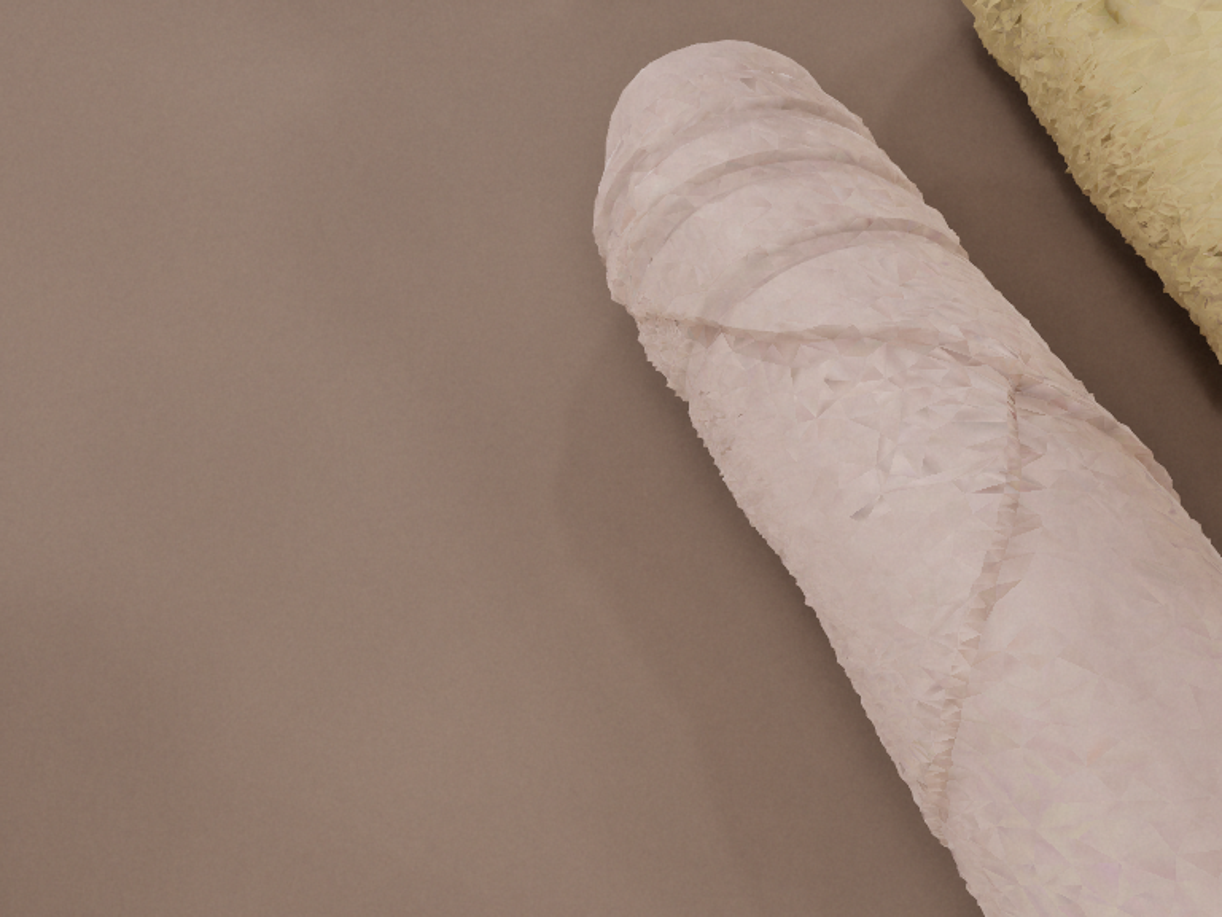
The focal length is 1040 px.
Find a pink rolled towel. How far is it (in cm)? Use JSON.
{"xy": [1014, 586], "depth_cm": 18.4}
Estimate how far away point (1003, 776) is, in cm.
18.3
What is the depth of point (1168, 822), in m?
0.166
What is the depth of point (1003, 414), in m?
0.194
